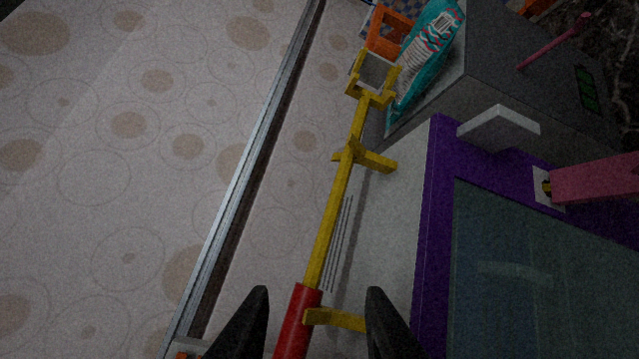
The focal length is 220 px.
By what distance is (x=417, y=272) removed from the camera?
0.13m

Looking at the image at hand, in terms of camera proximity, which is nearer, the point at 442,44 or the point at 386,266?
the point at 386,266

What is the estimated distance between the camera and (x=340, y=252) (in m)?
0.26

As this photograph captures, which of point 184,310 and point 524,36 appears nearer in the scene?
point 524,36

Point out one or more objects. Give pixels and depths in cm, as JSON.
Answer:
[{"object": "pink block", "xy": [570, 181], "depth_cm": 16.7}, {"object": "stick", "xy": [299, 342], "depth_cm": 14.0}]

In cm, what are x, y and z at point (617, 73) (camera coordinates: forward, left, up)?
(27.6, -36.9, 13.2)

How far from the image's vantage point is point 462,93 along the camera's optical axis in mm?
230

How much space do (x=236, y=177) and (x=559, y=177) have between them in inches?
16.99

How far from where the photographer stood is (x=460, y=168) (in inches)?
6.34

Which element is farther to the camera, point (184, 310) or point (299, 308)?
point (184, 310)

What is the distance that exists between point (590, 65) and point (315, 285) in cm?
43.3

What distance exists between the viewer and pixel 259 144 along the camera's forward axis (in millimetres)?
460

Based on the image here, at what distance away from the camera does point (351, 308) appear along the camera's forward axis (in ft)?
0.63

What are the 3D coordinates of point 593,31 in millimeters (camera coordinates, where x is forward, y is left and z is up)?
(317, -389, 211)

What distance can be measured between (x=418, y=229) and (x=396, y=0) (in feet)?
1.65

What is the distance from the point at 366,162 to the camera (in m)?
0.20

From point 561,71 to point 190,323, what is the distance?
0.61 meters

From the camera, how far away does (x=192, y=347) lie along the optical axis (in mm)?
273
